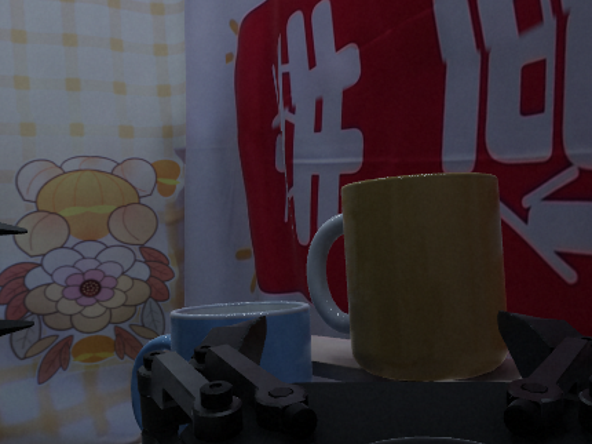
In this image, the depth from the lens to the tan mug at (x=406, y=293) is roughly 11 in.
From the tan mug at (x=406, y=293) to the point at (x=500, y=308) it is 2 in.
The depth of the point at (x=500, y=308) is 12 in.
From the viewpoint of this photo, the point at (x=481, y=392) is 5 in away.
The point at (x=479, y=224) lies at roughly 11 in from the camera.
